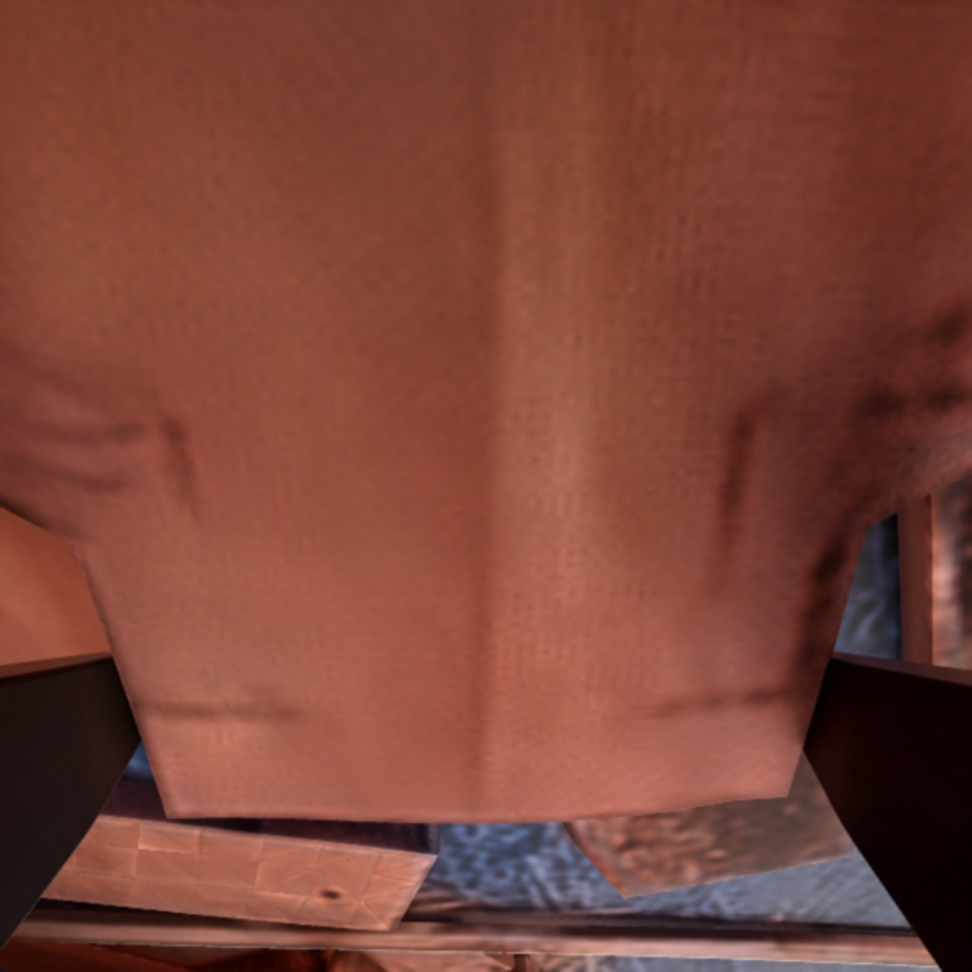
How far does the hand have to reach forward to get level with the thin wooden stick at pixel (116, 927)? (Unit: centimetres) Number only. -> 6.1
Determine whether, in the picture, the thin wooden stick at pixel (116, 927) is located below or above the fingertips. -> below
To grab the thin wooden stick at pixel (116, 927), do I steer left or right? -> left
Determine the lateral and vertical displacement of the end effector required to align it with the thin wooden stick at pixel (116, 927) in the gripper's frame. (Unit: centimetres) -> left by 8.3 and down by 9.3
